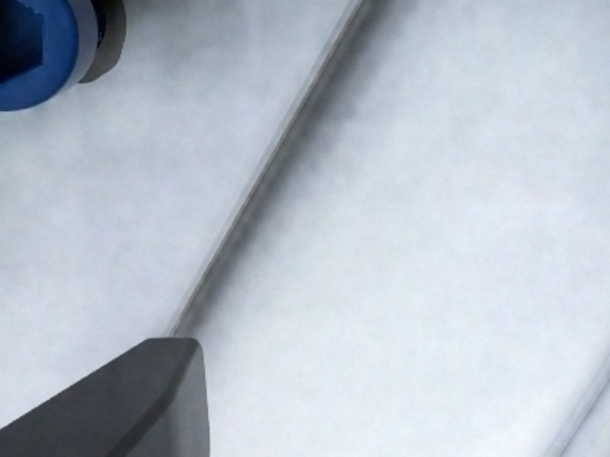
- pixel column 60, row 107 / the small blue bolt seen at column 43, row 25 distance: 0.8 inches
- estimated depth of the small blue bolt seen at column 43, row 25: 4.9 inches
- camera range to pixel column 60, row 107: 5.7 inches
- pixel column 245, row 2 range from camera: 5.6 inches
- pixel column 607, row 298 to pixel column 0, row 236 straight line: 2.5 inches
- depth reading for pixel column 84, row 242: 5.8 inches
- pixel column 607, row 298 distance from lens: 6.0 inches
